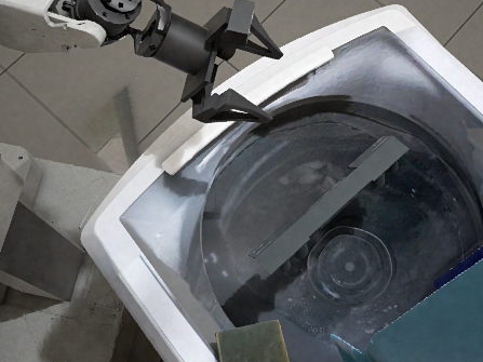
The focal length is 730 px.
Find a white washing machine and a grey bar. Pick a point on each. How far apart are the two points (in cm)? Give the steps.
White washing machine: pixel (130, 281), depth: about 94.0 cm
Grey bar: pixel (282, 240), depth: about 91.8 cm
Difference in the image plane: about 20.3 cm
Depth difference = 94.0 - 91.8 = 2.2 cm
Total distance = sqrt(difference in the image plane^2 + depth difference^2) = sqrt(20.3^2 + 2.2^2) = 20.4 cm
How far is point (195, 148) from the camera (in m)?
1.021
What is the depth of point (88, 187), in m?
1.746
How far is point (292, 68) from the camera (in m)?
1.070
